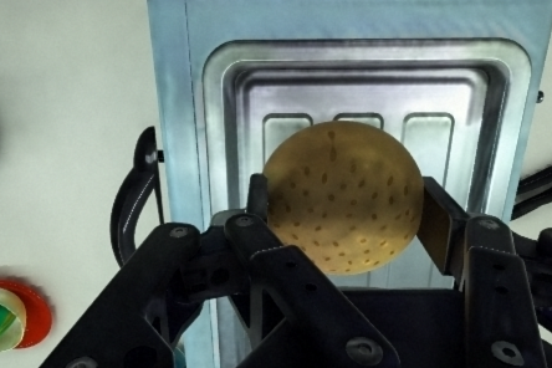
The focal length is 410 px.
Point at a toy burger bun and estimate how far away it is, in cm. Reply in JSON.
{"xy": [332, 189], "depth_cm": 14.6}
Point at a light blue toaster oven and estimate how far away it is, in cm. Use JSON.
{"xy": [521, 8], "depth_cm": 17.9}
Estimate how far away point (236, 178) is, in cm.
21.7
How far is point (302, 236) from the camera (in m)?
0.156
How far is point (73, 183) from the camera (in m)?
0.431
